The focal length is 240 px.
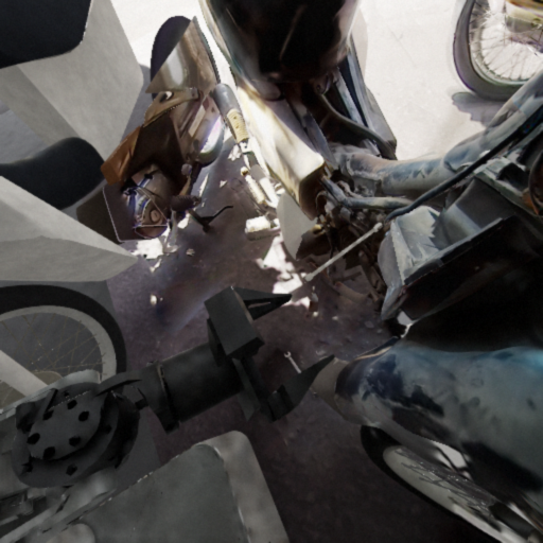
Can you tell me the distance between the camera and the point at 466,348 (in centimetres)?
22.7

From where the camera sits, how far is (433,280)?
0.191 m

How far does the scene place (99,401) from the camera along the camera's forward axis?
170mm

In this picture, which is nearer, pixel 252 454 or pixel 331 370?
pixel 331 370

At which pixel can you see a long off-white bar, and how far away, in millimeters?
[308,277], 374 millimeters

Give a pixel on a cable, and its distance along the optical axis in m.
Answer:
[507, 145], 0.120 m

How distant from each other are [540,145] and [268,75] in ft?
1.650

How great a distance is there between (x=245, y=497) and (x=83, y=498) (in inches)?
16.89

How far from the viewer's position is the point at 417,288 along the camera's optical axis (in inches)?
8.26

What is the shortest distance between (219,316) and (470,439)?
0.239m

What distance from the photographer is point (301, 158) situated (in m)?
0.469

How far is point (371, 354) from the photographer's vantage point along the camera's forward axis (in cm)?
38.9

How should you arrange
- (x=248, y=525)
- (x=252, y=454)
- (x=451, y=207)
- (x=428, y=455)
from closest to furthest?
(x=451, y=207) → (x=428, y=455) → (x=248, y=525) → (x=252, y=454)

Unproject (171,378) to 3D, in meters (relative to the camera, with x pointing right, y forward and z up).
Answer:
(-0.082, 0.197, -0.087)

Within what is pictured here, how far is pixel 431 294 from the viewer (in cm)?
20.7

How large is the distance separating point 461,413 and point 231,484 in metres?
0.438

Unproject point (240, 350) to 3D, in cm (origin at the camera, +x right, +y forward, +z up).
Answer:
(-2.0, 15.5, -5.1)

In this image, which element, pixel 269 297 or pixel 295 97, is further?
pixel 295 97

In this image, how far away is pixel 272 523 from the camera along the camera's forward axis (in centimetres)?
50.4
